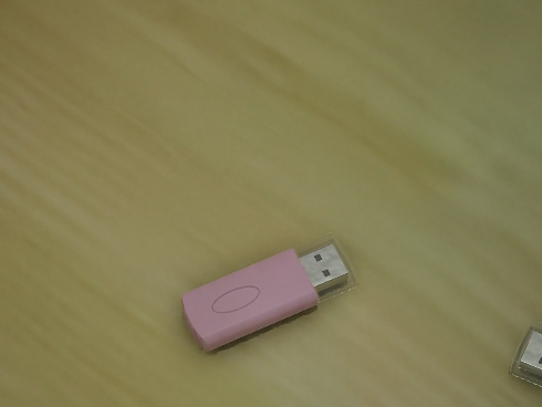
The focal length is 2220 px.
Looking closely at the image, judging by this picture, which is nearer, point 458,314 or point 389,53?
point 458,314

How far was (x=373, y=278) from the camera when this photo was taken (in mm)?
710

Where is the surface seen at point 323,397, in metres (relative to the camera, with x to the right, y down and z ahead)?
(0.016, 0.060, 0.690)

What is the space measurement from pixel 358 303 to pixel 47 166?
114 mm

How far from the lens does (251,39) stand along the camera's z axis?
0.75 meters

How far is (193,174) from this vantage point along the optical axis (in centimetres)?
72.9

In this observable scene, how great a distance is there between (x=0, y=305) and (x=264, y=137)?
0.342 ft

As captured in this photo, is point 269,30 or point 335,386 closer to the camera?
point 335,386

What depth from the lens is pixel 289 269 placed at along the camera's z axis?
2.303 feet

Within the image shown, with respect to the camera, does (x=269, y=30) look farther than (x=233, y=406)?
Yes

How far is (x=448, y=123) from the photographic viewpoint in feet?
2.42

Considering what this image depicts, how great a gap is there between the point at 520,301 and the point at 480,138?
61mm

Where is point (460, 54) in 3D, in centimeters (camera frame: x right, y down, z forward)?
(6.4, -5.0, 75.0)

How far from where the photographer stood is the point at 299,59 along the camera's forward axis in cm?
75.0

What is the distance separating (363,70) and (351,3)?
1.07 inches

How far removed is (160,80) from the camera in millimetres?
746

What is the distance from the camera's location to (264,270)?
2.303 feet

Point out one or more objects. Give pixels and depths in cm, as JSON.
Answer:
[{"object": "clear usb drive cap", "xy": [319, 252], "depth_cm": 70.5}, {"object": "pink usb drive", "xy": [247, 299], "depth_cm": 69.7}]
